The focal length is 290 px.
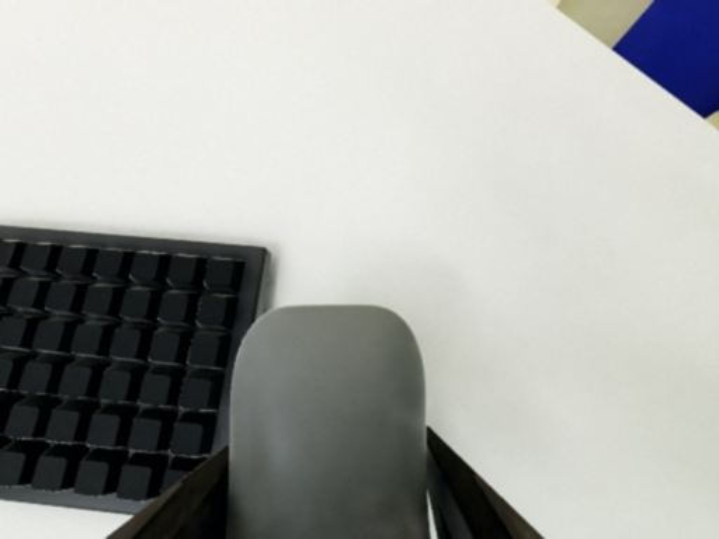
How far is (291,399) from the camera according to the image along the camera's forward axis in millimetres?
80

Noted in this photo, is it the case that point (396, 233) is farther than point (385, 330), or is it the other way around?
point (396, 233)

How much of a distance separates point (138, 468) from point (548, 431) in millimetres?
192

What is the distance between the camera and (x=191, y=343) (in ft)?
0.452

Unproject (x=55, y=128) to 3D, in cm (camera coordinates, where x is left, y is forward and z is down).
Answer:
(19.6, 18.7, -9.1)

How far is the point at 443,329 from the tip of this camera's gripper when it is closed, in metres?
0.082

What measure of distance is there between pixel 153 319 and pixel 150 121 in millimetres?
131

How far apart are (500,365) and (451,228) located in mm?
79

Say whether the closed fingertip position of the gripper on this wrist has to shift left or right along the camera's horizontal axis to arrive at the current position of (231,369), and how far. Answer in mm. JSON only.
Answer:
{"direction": "left", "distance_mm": 53}

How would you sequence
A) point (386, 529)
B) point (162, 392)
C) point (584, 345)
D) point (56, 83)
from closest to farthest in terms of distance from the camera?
point (386, 529) → point (162, 392) → point (584, 345) → point (56, 83)

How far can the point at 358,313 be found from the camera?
96 mm

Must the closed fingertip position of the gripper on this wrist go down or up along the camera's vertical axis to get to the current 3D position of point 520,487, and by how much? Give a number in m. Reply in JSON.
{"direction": "down", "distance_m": 0.041}

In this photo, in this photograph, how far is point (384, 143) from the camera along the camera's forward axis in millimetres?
182

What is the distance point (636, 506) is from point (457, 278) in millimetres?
135

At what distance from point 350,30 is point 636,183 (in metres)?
0.208

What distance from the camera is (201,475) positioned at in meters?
0.087

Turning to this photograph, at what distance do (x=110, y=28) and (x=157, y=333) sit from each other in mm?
224

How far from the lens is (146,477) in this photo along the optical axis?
126mm

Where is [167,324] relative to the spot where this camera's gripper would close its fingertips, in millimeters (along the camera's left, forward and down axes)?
(88, 41, -37)

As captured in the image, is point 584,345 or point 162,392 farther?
point 584,345

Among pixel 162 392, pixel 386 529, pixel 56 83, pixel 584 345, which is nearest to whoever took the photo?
pixel 386 529

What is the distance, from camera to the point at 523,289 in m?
0.161

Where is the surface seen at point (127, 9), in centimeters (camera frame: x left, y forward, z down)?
(16.6, 20.7, -18.6)

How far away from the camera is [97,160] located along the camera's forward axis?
18.2cm

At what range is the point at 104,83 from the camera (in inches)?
7.65

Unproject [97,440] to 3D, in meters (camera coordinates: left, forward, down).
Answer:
(0.117, 0.130, 0.076)

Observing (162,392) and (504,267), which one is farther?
(504,267)
